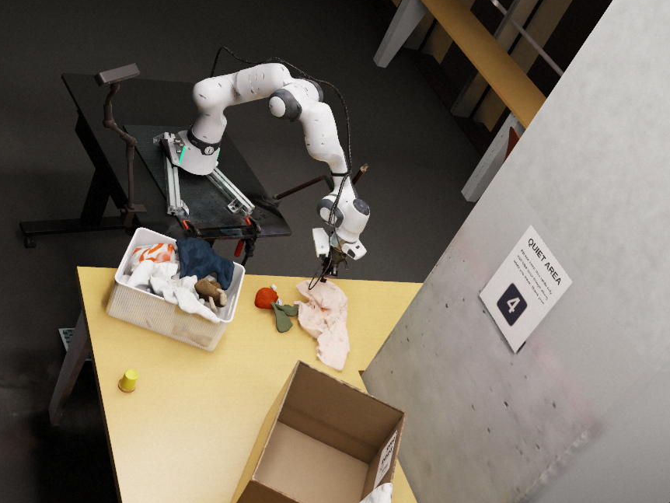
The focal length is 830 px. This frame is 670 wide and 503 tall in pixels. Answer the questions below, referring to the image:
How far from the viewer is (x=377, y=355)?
2813 millimetres

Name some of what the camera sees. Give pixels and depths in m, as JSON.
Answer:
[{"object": "navy blue cloth", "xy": [189, 251], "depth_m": 2.746}, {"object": "brown plush animal", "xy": [211, 292], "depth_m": 2.586}, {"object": "white storage container", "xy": [164, 313], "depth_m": 2.587}]

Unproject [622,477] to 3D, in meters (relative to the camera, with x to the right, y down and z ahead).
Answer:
(0.812, 0.638, 2.324)

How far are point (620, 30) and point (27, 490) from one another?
2.406 m

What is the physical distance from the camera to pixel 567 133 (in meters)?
2.145

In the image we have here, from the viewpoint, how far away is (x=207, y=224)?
3.006 m

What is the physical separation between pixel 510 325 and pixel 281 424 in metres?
0.790

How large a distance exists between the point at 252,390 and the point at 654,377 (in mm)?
1250

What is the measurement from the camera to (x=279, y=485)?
2.404 metres

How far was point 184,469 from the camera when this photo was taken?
232.2 cm

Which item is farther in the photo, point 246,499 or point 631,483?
point 631,483

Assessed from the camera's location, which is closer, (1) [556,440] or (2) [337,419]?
(1) [556,440]

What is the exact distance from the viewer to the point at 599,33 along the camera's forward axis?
207.1cm

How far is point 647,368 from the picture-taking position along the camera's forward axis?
189.4 centimetres

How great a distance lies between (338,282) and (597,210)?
1.363 m

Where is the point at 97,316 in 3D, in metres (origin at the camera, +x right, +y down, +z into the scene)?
(-0.741, 0.201, 2.600)

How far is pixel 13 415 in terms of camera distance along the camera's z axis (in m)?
3.090

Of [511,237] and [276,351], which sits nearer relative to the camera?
[511,237]
